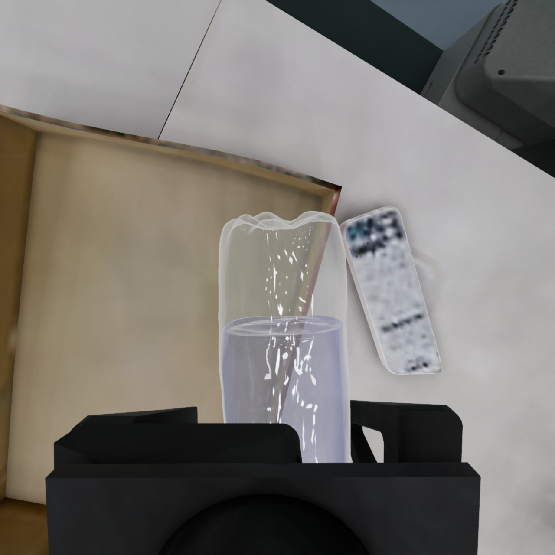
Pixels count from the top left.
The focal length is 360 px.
lateral move to align with the white remote control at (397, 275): right by 98 mm
the white remote control distance along gripper axis: 103 mm
Wrist-cam up/down from the tool axis toward the white remote control: up
